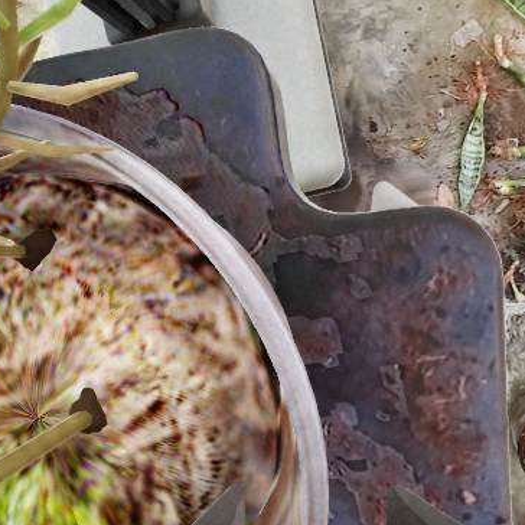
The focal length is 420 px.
I need to line up with pixel (x=175, y=456). How far sideways? Round it. Tell me briefly.
Answer:
Looks like 4 centimeters left.
To center pixel (x=149, y=123) on the gripper's axis, what sideways and vertical motion is required? Round it. Tell me briefly.
Answer:
Move 7 centimeters left and 10 centimeters up.
How far left or right, up or down, and forward or back must the fingertips move to reach pixel (x=140, y=232)? Round it. Tell me briefly.
Answer:
Estimate: 5 centimeters left, 6 centimeters up and 4 centimeters forward.
Give the along-axis distance from the fingertip plane to pixel (x=175, y=456). Round it. Tell me briefly.
Answer:
3 centimeters in the pointing direction.
How far does the TCP still need to travel forward to reach the level of pixel (x=149, y=123)? Round it. Tell me briefly.
Answer:
13 centimeters ahead.
